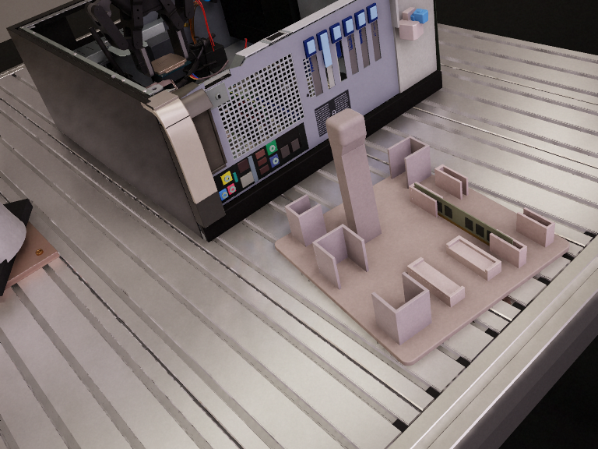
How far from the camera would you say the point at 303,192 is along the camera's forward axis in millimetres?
750

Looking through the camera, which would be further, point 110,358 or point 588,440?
point 588,440

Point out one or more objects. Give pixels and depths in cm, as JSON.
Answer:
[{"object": "grey parts holder tray", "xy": [395, 281], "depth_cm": 58.7}, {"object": "green memory stick", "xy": [467, 225], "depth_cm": 61.2}, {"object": "silver cpu", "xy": [163, 69], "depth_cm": 75.3}]

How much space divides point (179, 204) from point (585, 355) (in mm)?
1090

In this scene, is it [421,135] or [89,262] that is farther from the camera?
[421,135]

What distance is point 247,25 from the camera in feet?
3.376

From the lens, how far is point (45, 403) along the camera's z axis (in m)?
0.570

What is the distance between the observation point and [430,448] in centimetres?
45.8

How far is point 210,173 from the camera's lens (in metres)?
0.651

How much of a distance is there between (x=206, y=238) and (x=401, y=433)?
32.3 cm

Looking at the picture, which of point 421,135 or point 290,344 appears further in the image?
point 421,135

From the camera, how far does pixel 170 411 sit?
537mm

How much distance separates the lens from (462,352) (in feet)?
1.701

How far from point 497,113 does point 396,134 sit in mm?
131

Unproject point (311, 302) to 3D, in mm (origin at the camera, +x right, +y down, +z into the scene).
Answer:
(12, 76, 600)

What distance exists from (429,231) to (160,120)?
0.295 meters

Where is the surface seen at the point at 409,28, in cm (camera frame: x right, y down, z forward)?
(13.7, -24.3, 75.4)

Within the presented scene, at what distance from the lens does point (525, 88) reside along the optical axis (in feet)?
2.706
